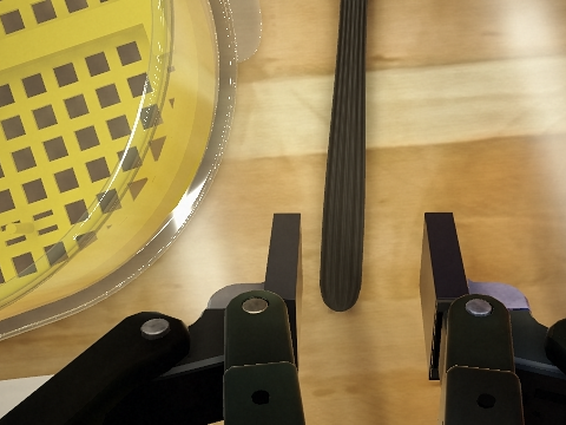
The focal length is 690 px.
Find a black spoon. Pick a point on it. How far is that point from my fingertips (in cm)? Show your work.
Where the fingertips would meet: at (363, 246), depth ≈ 17.8 cm
Black spoon: at (350, 139), depth ≈ 23.5 cm
Forward = object depth − fingertip depth = 23.5 − 17.8 = 5.7 cm
Right of the fingertips ≈ -0.3 cm
Down from the fingertips ≈ -3.3 cm
Total distance = √(forward² + right² + down²) = √(5.7² + (-0.3)² + (-3.3)²) = 6.6 cm
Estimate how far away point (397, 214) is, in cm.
24.0
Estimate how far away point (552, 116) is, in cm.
24.1
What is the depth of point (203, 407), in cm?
13.2
